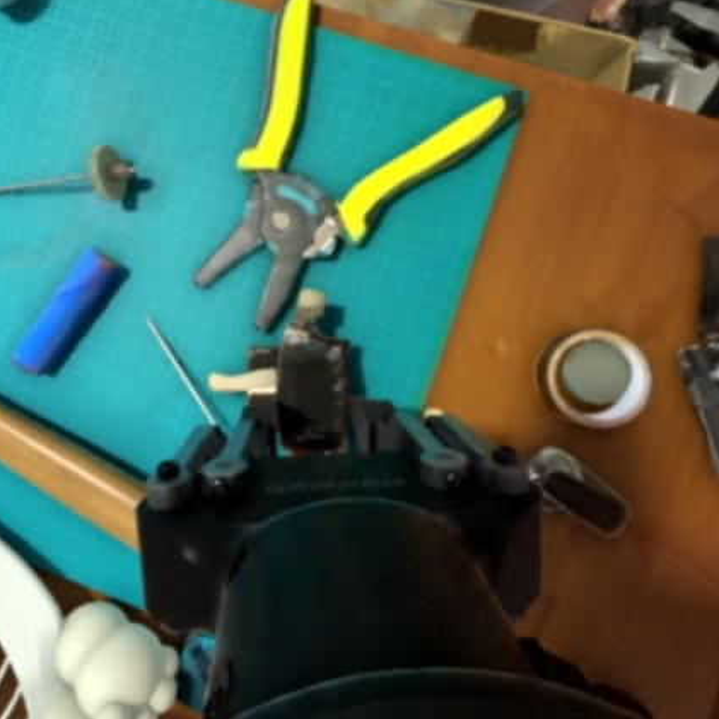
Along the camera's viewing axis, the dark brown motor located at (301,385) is 0.22 m out.
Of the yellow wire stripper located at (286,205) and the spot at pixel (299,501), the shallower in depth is the spot at pixel (299,501).
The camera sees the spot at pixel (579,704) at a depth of 0.04 m.
